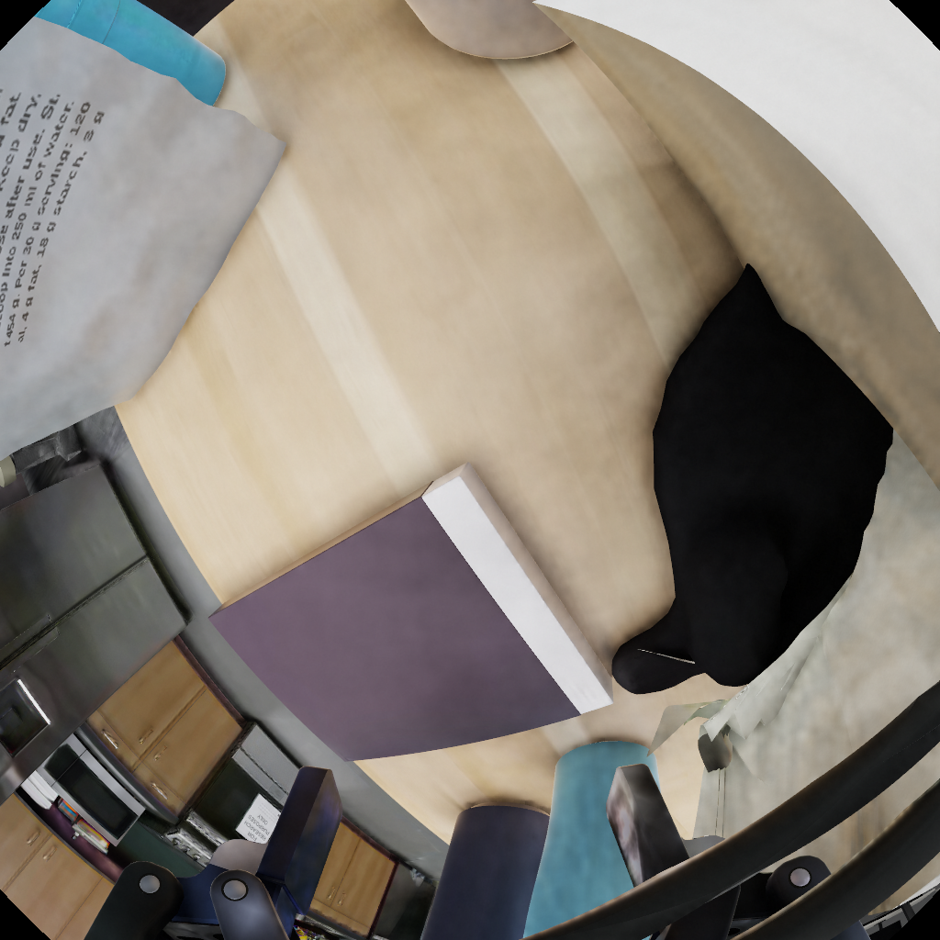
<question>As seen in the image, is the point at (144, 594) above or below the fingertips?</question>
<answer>above</answer>
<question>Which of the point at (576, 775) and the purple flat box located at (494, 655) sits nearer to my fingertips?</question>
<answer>the purple flat box located at (494, 655)</answer>
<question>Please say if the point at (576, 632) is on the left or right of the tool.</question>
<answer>right</answer>
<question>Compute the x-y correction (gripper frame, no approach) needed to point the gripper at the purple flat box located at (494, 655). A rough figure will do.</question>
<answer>1 cm to the right, then 2 cm down</answer>
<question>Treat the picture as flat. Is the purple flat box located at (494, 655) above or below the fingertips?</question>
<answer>above</answer>
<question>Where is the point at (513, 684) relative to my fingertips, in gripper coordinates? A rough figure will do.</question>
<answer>2 cm to the right, then 4 cm down, then 10 cm forward</answer>
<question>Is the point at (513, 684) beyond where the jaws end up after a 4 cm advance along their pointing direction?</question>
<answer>yes</answer>
